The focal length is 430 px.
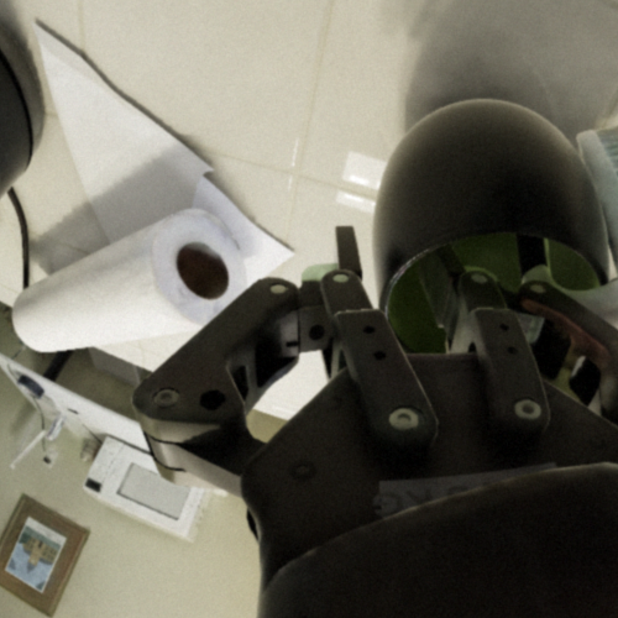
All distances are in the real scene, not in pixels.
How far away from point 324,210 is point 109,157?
160 mm

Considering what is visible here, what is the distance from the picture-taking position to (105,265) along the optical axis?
275 mm

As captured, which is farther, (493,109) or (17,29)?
(17,29)

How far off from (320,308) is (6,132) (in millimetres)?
252

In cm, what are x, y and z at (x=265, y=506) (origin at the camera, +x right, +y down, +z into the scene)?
(-0.7, 3.4, 6.9)

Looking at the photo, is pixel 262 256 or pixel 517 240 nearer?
pixel 517 240

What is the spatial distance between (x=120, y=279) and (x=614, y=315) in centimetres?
26.5

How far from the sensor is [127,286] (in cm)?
25.9

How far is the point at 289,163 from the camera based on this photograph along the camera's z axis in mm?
248

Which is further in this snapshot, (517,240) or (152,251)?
(152,251)

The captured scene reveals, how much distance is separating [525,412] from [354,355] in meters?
0.038

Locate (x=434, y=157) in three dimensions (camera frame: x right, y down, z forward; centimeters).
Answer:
(4.5, -5.3, 14.3)

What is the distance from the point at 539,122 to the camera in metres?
0.143

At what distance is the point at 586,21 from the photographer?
0.454ft

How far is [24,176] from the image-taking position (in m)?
0.318

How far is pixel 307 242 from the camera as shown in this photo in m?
0.295

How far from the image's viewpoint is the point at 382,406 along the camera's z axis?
3.11 inches

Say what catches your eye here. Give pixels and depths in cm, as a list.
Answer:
- white paper sheet [113,171]: 28.3 cm
- white paper towel roll [106,293]: 27.5 cm
